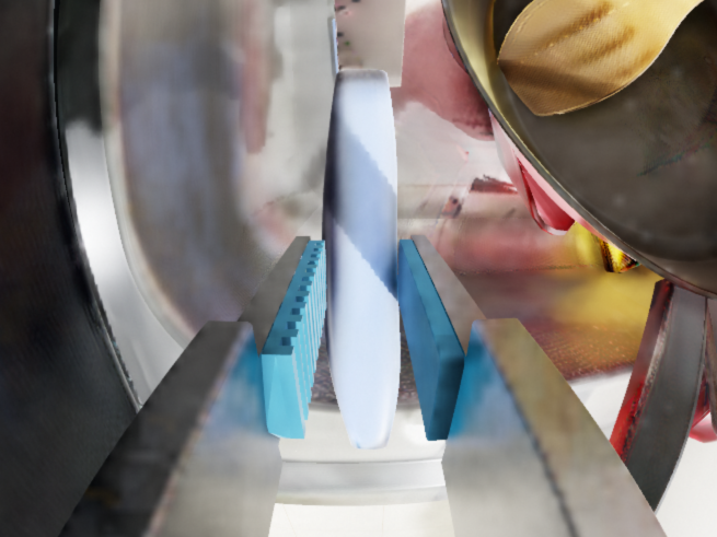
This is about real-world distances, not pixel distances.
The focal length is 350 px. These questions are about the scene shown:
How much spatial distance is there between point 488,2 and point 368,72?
0.113 m

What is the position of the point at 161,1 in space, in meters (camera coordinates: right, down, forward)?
(-0.080, -0.112, 0.097)

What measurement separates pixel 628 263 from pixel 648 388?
15.9 centimetres

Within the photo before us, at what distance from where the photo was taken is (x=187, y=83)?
129 millimetres

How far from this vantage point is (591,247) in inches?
8.56

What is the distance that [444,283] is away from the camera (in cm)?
5.8

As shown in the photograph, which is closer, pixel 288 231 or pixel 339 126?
pixel 339 126

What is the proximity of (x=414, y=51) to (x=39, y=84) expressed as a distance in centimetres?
19.2

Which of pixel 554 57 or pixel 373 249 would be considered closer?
pixel 373 249

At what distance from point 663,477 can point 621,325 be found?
0.371 feet

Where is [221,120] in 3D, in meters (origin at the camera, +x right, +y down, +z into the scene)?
(-0.072, -0.080, 0.163)

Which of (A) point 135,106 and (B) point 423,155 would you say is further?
(B) point 423,155

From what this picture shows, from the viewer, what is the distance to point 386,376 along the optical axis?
0.288 feet

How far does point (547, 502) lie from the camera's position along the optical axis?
0.017 metres

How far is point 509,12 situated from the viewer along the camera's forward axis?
0.426 ft

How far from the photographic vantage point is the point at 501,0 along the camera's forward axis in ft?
0.418

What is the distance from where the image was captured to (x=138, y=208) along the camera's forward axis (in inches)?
4.18
